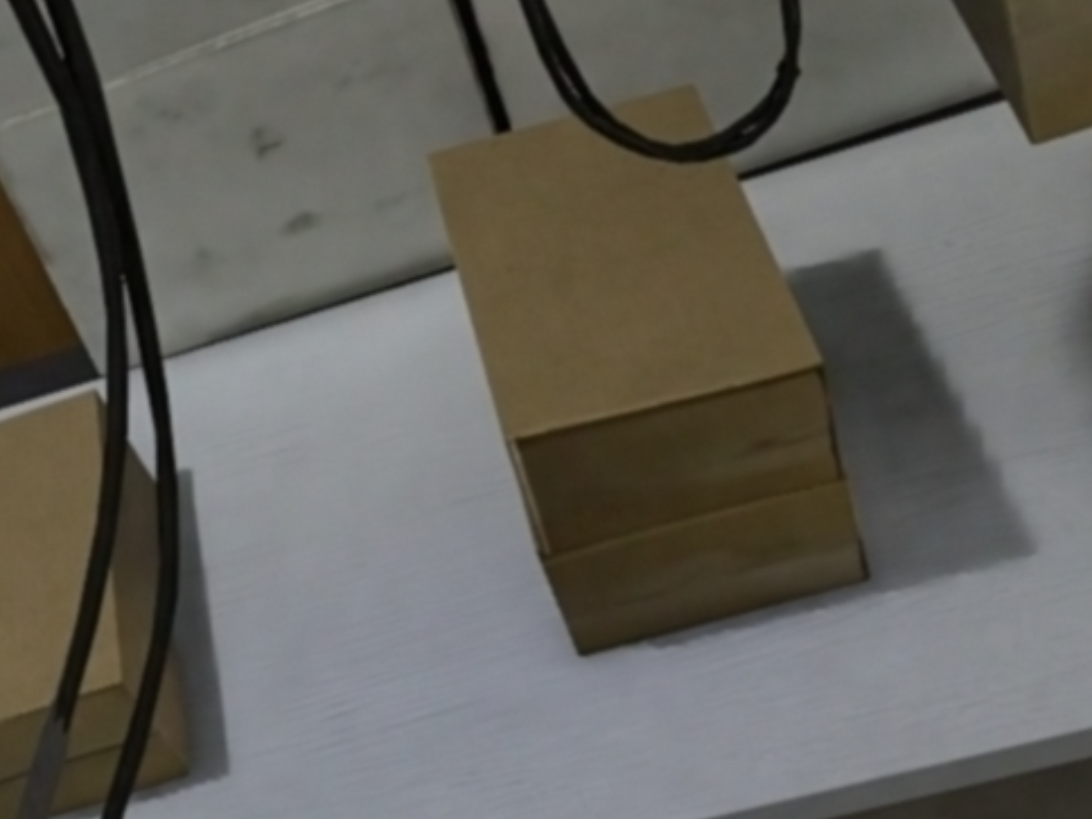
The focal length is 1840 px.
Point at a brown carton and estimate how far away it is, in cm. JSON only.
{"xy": [632, 418], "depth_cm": 82.0}
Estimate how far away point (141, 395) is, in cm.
117.6
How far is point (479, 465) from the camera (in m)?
1.046
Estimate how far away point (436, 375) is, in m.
1.104
